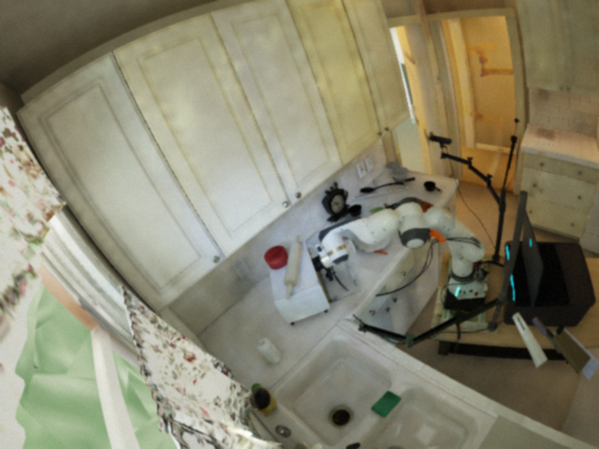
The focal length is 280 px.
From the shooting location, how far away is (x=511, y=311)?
1009 millimetres

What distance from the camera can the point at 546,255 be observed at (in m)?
1.011

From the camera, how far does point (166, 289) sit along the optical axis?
0.994 metres

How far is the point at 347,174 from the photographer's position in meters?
1.948

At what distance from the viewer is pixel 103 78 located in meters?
0.656

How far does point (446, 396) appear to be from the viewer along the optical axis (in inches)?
31.88

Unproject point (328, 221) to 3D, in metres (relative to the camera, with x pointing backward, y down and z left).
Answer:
(-1.896, -0.022, -0.199)

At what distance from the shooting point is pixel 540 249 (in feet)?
3.461

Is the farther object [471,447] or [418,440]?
[418,440]

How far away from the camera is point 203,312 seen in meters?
1.481

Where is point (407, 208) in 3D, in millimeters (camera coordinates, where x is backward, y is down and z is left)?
(-1050, -64, -425)

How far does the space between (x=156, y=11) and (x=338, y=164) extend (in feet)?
3.725

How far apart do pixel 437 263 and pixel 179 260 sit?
5.796ft

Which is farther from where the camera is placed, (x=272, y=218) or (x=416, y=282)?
(x=416, y=282)

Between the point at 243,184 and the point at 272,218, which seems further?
the point at 272,218

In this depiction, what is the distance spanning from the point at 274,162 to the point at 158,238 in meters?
0.566

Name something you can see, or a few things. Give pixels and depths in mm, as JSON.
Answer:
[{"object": "black box", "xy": [549, 280], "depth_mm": 912}, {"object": "cabinet door", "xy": [93, 166], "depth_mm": 718}]

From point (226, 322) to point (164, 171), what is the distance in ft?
3.164
